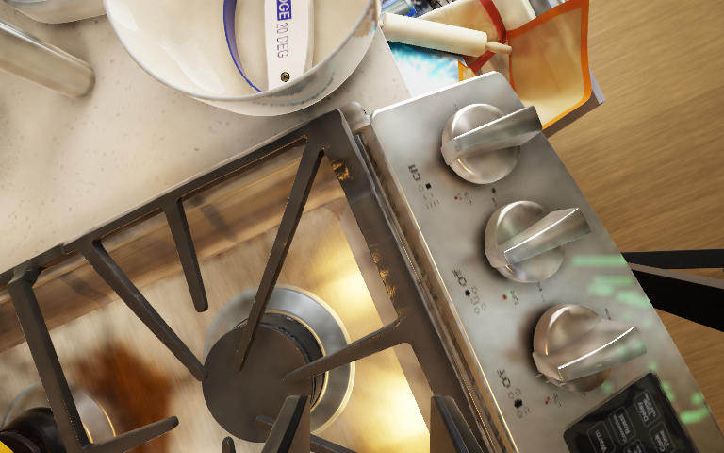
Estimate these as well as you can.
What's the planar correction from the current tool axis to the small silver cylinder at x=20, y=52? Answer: Left: 23.2 cm / up: 17.8 cm.
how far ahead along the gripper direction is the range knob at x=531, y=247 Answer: About 8.8 cm.
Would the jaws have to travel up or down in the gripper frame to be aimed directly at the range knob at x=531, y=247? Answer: Up.
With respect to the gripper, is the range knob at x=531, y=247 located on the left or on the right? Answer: Right.
